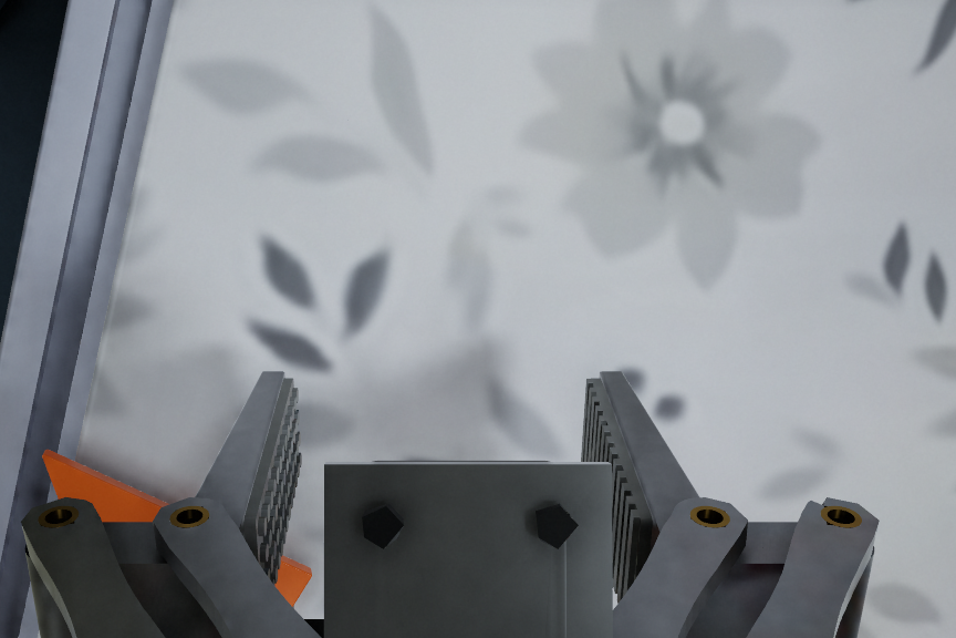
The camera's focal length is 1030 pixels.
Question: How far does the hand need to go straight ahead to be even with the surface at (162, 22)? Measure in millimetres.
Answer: 59

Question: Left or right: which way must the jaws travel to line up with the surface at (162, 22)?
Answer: left

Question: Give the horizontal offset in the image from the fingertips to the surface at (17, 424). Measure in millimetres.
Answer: left 108

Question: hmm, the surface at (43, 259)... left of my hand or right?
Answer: left

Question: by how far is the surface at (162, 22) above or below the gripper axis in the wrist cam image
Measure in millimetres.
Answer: up 76

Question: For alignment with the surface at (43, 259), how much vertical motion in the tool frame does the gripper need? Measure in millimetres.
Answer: up 21

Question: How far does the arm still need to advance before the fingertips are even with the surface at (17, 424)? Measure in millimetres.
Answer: 33

